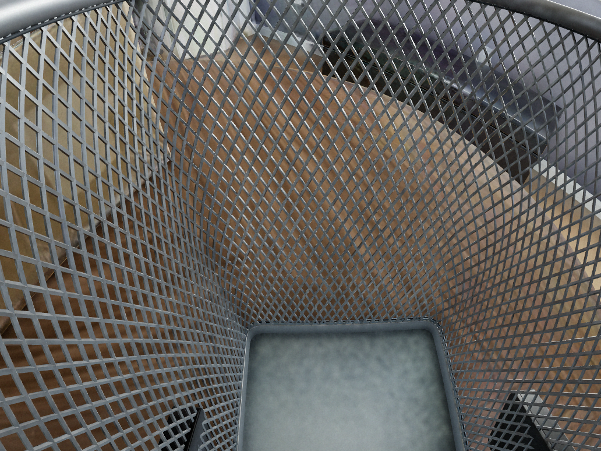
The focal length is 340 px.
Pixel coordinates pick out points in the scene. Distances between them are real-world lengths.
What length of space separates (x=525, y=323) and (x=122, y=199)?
8.8cm

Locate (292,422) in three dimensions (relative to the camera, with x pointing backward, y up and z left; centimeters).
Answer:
(-9.0, -5.8, 0.3)

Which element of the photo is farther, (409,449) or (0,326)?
(0,326)

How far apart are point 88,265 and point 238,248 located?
0.178ft

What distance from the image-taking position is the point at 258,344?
4.35 inches

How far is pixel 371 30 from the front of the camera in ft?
5.25

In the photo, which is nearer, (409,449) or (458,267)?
(409,449)

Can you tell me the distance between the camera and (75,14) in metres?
0.04

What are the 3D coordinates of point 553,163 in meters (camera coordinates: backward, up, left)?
(-0.062, 0.014, -0.057)

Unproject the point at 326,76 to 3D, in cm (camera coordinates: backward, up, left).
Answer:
(-26.3, 12.3, -2.1)

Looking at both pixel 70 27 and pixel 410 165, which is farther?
pixel 70 27

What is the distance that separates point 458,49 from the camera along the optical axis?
2.49 inches

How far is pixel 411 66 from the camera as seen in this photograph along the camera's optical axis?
136.1 cm

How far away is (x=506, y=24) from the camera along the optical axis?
1246mm

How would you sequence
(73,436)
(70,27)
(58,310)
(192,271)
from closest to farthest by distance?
(73,436) < (192,271) < (70,27) < (58,310)

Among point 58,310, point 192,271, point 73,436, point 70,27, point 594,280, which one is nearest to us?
point 73,436

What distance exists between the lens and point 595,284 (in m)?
1.15

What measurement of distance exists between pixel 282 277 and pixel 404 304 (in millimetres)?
42

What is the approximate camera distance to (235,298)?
3.95 inches

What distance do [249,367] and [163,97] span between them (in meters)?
0.23

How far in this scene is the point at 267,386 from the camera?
0.10 m

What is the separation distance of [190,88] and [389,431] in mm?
267

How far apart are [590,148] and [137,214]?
0.632ft
